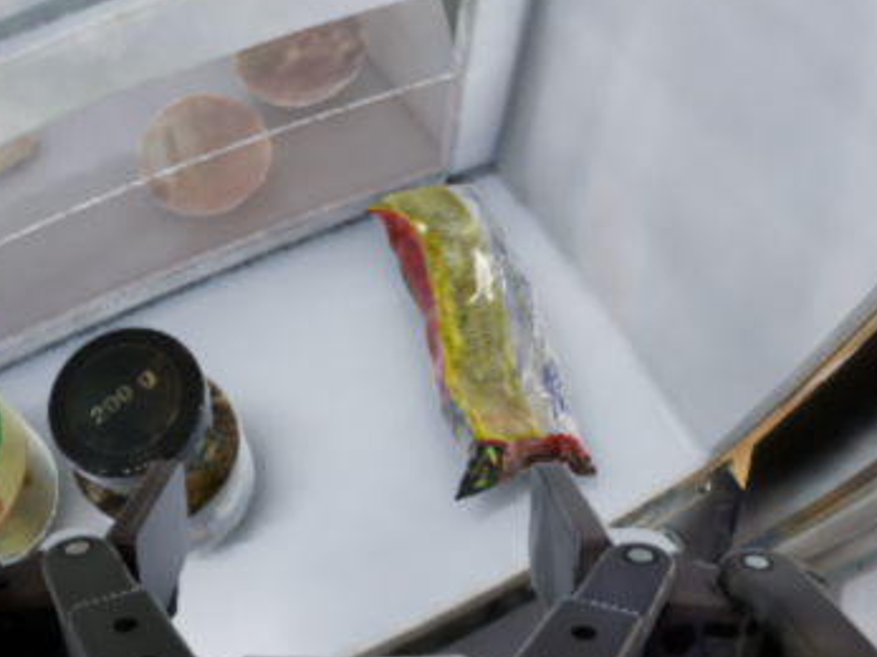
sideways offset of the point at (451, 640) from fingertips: right by 42 mm
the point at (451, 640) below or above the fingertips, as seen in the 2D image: below
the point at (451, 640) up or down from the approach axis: down
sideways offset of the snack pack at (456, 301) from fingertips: right by 41 mm
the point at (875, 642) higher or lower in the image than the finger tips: lower
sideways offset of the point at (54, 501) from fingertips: left by 139 mm
